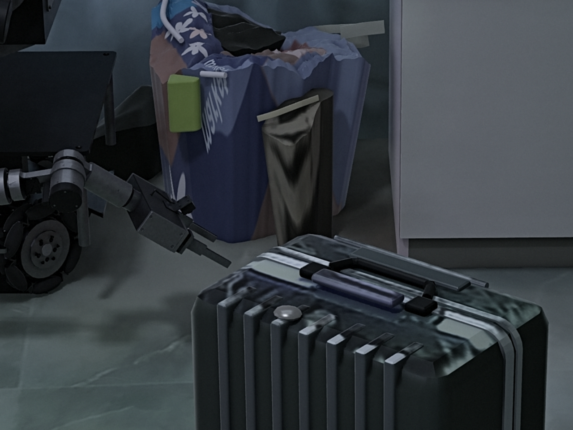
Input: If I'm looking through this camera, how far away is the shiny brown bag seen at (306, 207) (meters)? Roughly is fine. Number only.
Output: 4.2
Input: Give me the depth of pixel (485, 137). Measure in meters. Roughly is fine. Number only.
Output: 4.0
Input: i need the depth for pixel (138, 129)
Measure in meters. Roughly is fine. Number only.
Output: 4.5
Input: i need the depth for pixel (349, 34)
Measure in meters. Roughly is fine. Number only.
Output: 4.4
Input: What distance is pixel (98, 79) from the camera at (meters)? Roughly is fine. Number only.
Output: 4.2
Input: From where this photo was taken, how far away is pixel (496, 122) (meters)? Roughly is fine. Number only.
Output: 4.0
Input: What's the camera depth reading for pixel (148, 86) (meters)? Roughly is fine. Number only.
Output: 4.6
